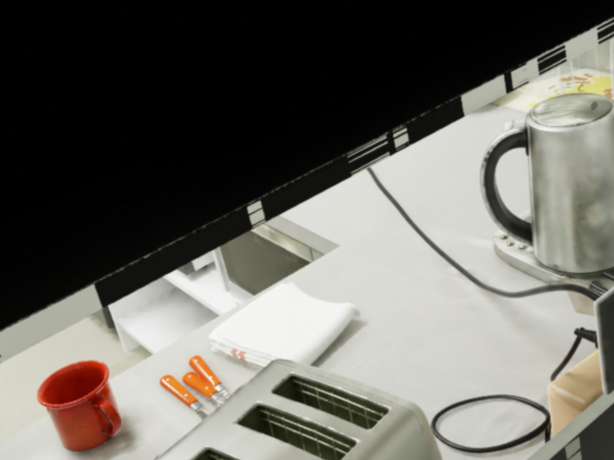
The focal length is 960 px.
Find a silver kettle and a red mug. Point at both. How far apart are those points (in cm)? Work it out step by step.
Silver kettle: pixel (593, 221), depth ≈ 133.0 cm
Red mug: pixel (96, 411), depth ≈ 122.2 cm
Offset across the image ≈ 69.1 cm
Depth offset = 133.0 − 122.2 = 10.8 cm
Distance = √(offset across the image² + depth offset²) = √(69.1² + 10.8²) = 69.9 cm
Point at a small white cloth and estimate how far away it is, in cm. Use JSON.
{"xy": [295, 316], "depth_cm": 138.4}
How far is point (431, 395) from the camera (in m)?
1.23
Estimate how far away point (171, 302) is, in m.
3.03
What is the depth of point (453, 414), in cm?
118.7
